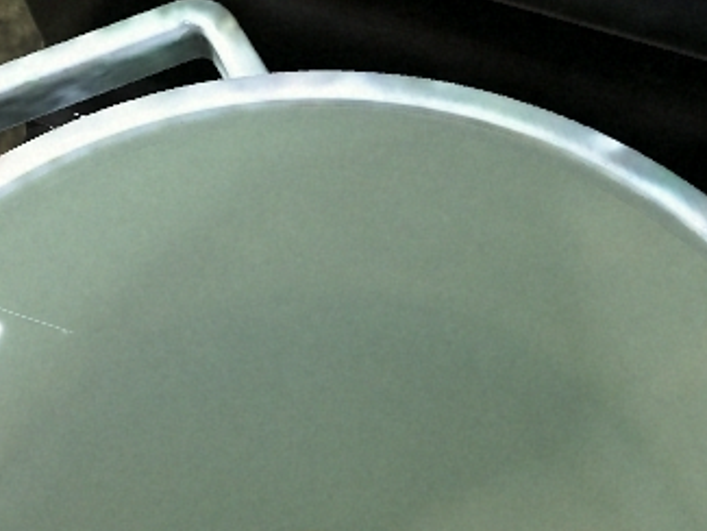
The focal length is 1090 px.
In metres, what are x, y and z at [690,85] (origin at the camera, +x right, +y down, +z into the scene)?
(0.085, -0.045, 0.281)

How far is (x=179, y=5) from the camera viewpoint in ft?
0.848

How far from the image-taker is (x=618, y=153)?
0.230 m

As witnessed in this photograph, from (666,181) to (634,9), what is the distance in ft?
0.116

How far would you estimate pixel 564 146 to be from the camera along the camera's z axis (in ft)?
0.758

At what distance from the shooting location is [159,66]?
26.8cm

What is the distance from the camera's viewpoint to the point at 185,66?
34.2cm

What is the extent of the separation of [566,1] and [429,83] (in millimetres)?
33

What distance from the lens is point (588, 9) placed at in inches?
8.86

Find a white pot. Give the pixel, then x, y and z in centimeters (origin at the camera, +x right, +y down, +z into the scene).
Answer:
(140, 44), at (-5.0, -5.2, 25.7)

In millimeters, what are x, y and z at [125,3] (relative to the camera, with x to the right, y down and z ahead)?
(-67, -76, 321)

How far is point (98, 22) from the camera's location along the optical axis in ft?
1.103

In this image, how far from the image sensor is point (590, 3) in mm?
223
